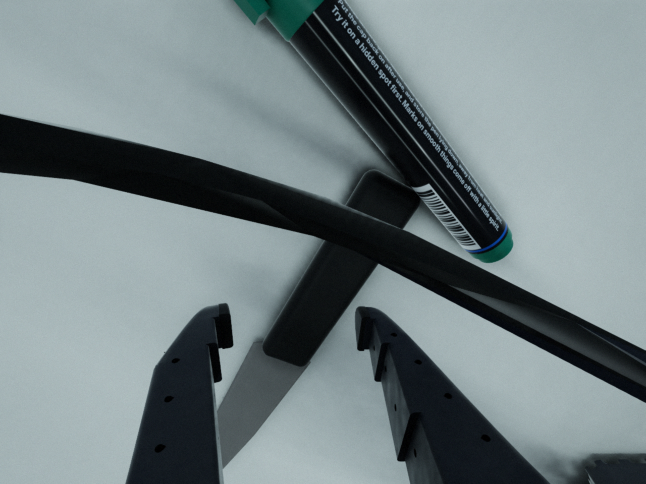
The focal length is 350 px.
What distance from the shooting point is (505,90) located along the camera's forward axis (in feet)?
0.35

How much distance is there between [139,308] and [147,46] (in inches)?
3.85

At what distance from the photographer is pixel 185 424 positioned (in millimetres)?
63

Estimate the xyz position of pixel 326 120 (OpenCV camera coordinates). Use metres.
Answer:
(0.001, -0.039, 0.111)

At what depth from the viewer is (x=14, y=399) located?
0.17 metres

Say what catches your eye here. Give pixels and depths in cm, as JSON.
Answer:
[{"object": "marker", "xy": [417, 160], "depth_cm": 10.1}, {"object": "knife", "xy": [310, 320], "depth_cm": 13.7}]

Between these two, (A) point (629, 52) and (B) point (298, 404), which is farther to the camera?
(B) point (298, 404)

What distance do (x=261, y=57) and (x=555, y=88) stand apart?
91 millimetres

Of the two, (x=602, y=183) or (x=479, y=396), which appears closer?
(x=602, y=183)

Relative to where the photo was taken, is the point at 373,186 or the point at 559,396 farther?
the point at 559,396

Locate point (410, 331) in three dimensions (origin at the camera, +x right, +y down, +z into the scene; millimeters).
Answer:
(39, 40, 154)

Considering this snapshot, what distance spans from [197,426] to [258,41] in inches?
3.87

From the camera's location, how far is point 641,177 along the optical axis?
123 millimetres

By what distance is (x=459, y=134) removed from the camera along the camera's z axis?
114 mm

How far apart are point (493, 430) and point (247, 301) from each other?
0.10 meters

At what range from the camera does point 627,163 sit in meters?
0.12

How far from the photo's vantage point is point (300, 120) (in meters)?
0.11

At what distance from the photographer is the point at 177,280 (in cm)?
13.8
